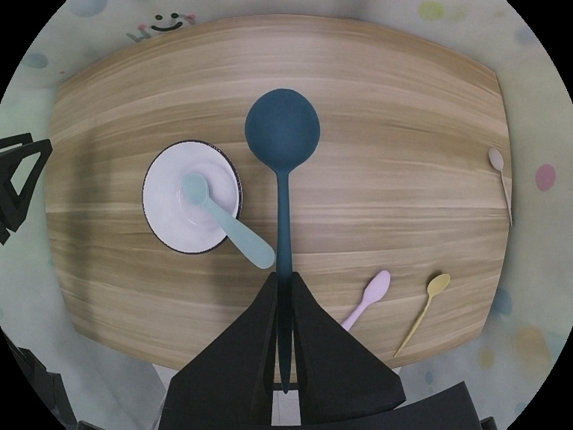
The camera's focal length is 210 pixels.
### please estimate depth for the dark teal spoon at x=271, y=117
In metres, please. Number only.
0.108

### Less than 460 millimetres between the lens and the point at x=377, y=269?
Yes

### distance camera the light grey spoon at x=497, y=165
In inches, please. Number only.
9.1

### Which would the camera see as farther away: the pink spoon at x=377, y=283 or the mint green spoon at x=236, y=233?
pink spoon

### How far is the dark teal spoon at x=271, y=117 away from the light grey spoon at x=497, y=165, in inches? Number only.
15.6

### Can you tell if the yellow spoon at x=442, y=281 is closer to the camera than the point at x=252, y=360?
No

